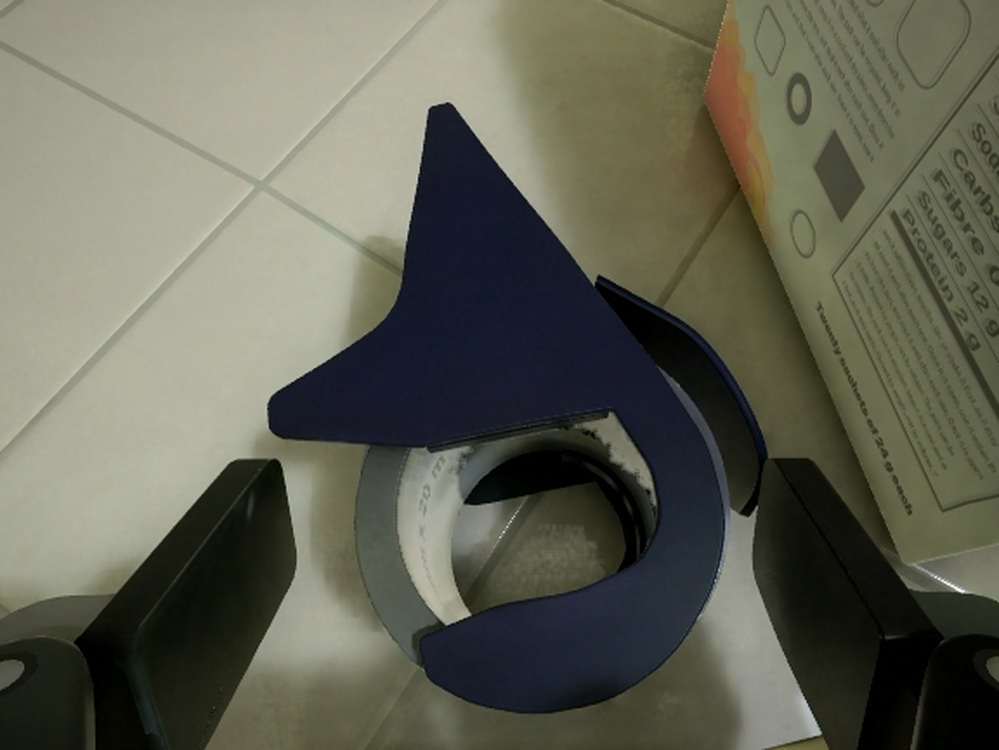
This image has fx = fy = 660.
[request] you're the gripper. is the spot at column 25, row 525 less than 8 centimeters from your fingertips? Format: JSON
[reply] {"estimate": false}
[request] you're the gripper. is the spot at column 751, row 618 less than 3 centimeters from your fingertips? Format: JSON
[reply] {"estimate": false}
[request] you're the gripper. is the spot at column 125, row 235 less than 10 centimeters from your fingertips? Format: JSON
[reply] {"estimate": false}
